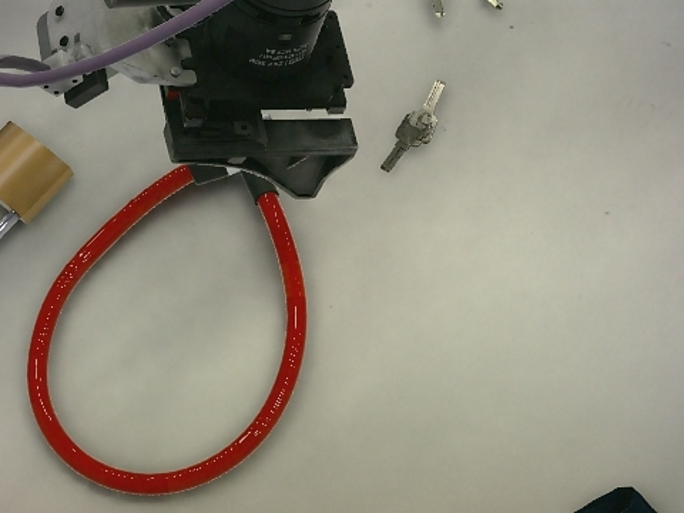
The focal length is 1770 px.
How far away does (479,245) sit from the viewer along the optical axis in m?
1.085

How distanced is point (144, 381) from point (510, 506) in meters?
0.235

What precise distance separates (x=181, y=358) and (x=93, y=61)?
0.401 meters

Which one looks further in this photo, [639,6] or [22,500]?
[639,6]

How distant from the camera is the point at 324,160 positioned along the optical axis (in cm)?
97.6

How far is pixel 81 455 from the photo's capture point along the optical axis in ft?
3.445

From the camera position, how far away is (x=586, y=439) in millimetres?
1027

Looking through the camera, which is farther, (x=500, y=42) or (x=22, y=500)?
(x=500, y=42)

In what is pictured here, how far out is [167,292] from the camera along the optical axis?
1.100 m

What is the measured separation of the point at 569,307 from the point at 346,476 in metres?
0.167

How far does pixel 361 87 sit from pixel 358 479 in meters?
0.262

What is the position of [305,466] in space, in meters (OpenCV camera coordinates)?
(-0.021, 0.124, 1.042)

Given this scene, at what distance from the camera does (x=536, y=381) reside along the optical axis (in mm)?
1045

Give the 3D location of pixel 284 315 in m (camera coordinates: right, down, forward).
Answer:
(-0.035, 0.036, 1.083)

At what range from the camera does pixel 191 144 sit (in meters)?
0.905

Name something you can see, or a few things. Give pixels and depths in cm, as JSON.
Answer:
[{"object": "large brass padlock", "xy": [19, 174], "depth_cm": 112.7}, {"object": "red cable lock", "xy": [59, 439], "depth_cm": 105.5}, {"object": "silver keys", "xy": [423, 121], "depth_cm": 112.2}]

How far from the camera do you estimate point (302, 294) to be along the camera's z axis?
3.523ft
